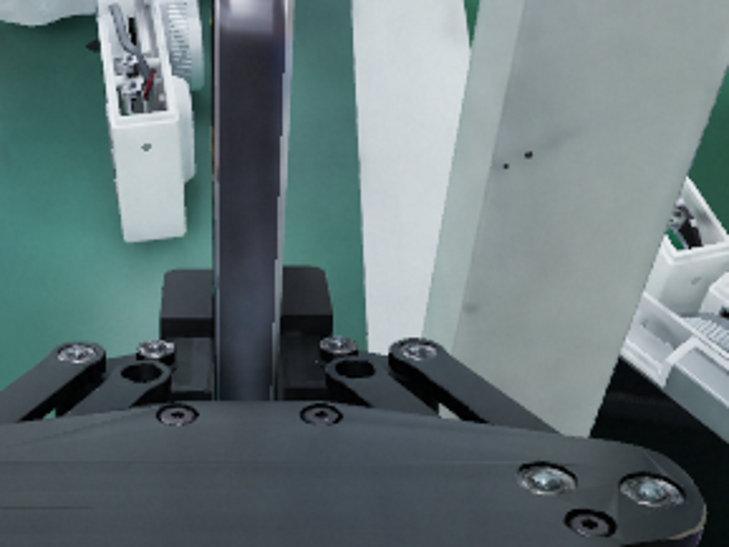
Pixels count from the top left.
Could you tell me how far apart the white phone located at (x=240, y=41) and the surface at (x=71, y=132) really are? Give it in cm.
36.1 centimetres
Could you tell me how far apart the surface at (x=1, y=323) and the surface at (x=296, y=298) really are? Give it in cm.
26.1 centimetres
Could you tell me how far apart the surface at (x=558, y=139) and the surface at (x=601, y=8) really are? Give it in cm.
3.1 centimetres
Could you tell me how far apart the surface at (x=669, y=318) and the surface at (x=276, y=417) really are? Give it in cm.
25.6 centimetres
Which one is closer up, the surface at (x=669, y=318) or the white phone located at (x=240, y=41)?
The white phone located at (x=240, y=41)
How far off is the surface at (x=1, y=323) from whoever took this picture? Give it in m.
0.412 metres
